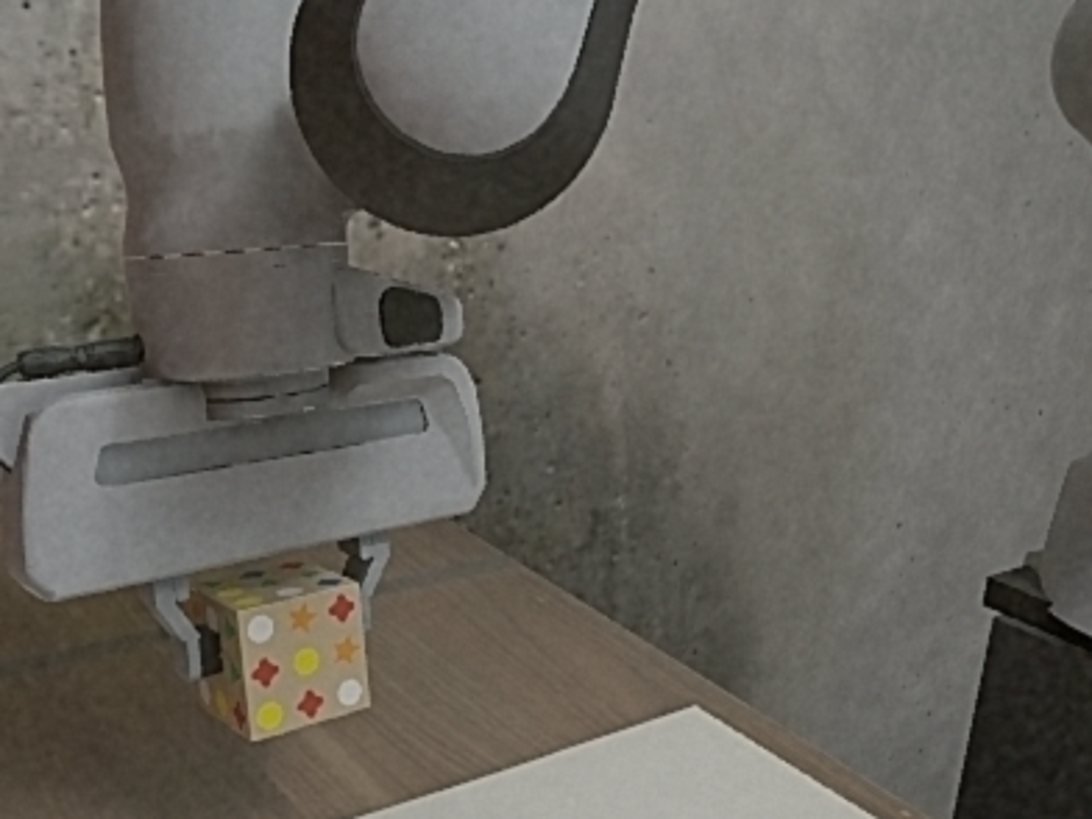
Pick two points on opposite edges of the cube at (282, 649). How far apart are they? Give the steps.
True size ~ 5.7 cm
Edges: (223, 657), (364, 640)
Size in pixels = sqrt((364 - 223)**2 + (657 - 640)**2) = 142 px
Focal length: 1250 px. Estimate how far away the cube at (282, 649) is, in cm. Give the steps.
Depth = focal length * true size / size in pixels = 1250 * 5.7 / 142 = 50.2 cm
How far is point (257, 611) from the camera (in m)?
0.485
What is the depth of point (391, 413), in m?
0.523
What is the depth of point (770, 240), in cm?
120.8
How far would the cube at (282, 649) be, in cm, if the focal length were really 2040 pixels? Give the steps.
Depth = focal length * true size / size in pixels = 2040 * 5.7 / 142 = 81.9 cm
